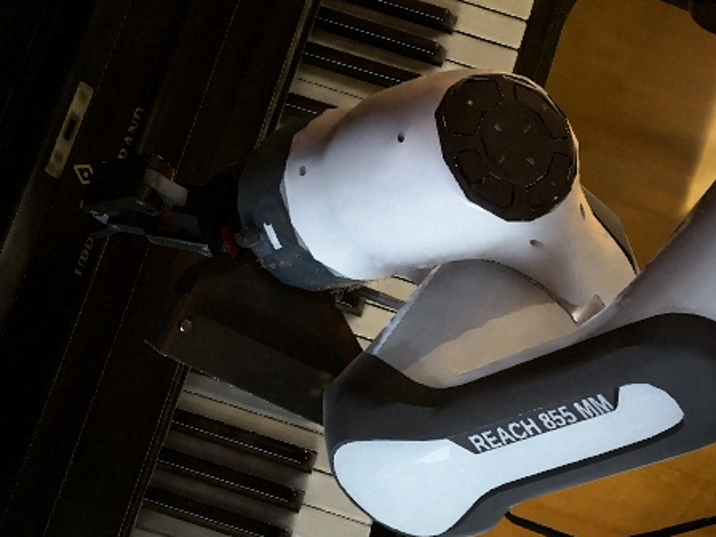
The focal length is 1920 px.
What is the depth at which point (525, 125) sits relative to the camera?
0.859 meters

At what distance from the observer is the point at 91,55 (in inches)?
42.40

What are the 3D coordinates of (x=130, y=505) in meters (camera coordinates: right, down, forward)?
(-0.137, 0.143, 1.160)

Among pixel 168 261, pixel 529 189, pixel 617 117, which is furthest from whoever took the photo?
pixel 617 117

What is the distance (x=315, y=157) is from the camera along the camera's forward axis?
3.039 ft

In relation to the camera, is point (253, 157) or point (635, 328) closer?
point (635, 328)

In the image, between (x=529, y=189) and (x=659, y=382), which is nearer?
(x=659, y=382)

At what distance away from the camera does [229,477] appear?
4.035 ft

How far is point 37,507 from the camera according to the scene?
1092mm

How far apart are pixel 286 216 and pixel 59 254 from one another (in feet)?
0.739

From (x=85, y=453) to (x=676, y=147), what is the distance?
119.1cm

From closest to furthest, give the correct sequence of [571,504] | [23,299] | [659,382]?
[659,382] < [23,299] < [571,504]

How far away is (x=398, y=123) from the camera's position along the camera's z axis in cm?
86.4

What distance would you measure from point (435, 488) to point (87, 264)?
0.345 metres

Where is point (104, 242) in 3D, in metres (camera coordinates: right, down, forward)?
(-0.149, -0.015, 1.130)

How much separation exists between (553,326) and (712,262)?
16.7 centimetres

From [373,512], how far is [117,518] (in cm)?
29.8

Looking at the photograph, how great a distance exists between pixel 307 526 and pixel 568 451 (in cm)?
45.8

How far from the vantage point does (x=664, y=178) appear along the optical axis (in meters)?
2.161

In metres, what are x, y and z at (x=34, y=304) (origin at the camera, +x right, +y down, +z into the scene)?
(-0.186, 0.021, 1.103)

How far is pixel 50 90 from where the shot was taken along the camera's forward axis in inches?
42.16

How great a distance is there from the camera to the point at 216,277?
3.158 feet

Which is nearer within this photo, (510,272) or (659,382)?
(659,382)
